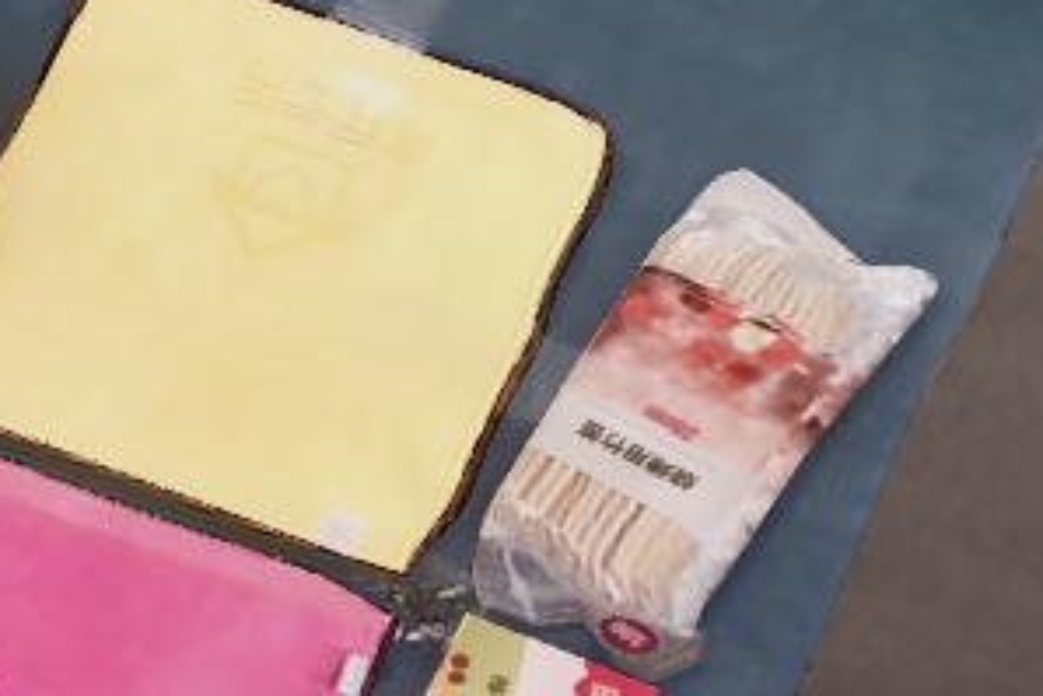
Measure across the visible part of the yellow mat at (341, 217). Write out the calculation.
Actual size ~ 28.9 cm
Edge pixels: (28, 103), (555, 295)
Apparent size = sqrt((555 - 28)**2 + (295 - 103)**2) = 561 px
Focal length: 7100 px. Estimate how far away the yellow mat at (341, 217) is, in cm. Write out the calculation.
Distance = focal length * actual size / apparent size = 7100 * 28.9 / 561 = 365.8 cm
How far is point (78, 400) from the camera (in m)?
3.517
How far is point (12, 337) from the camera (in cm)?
353.8
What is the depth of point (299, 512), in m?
3.482
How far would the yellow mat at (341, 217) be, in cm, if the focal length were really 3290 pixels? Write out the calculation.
Distance = focal length * actual size / apparent size = 3290 * 28.9 / 561 = 169.5 cm
